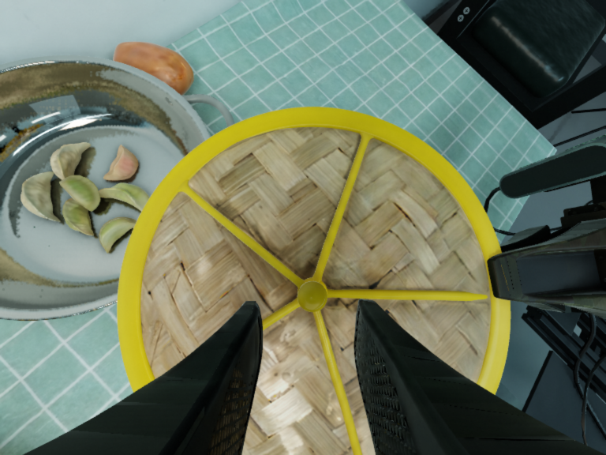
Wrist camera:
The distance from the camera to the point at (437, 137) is 18.7 inches.
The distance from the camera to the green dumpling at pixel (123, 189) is 12.0 inches.
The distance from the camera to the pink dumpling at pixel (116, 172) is 12.8 inches.
